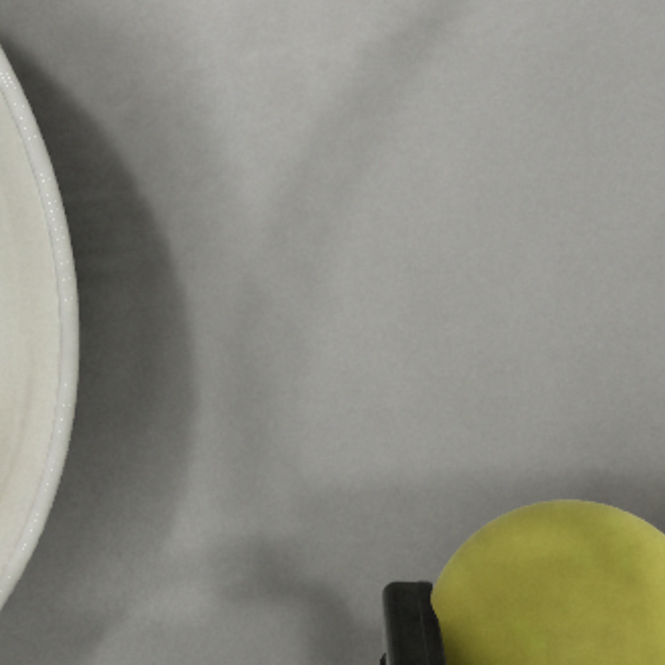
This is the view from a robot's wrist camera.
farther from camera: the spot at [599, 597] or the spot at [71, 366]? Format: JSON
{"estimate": "spot at [71, 366]"}
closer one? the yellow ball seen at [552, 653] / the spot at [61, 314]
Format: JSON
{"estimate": "yellow ball seen at [552, 653]"}
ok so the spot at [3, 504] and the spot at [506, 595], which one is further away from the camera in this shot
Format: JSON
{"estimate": "spot at [3, 504]"}
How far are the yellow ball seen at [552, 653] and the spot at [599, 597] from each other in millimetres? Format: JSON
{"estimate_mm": 9}
